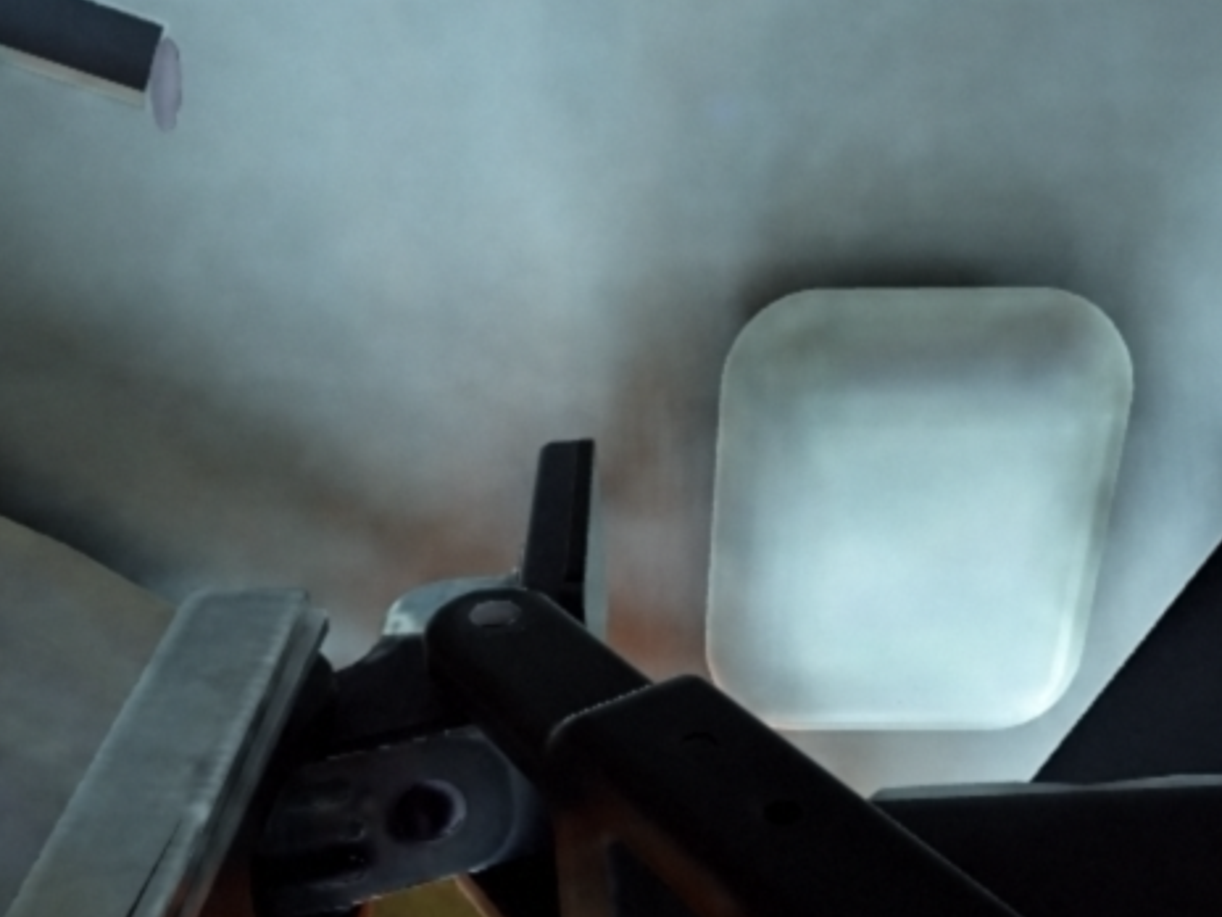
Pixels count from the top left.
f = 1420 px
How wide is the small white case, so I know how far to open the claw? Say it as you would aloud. Forty-three millimetres
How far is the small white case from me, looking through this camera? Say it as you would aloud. One hundred fifty millimetres
